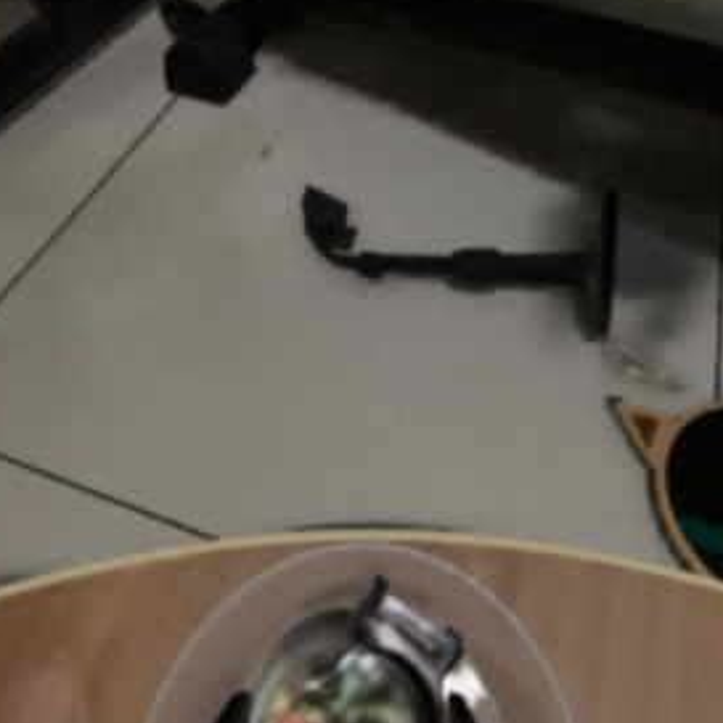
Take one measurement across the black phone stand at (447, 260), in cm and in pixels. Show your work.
Real size ≈ 24.2 cm
Edges: (328, 259), (613, 262)
Size in the image = √((613 - 328)² + (262 - 259)²) = 285 px
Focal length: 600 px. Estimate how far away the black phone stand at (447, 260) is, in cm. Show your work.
Distance from the camera = focal length × real size / size in the image = 600 × 24.2 / 285 = 50.9 cm
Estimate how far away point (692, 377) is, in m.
0.483
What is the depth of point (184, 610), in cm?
13.4
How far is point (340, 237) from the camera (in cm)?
56.3
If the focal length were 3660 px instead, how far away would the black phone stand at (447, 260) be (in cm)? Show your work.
Distance from the camera = focal length × real size / size in the image = 3660 × 24.2 / 285 = 310.8 cm
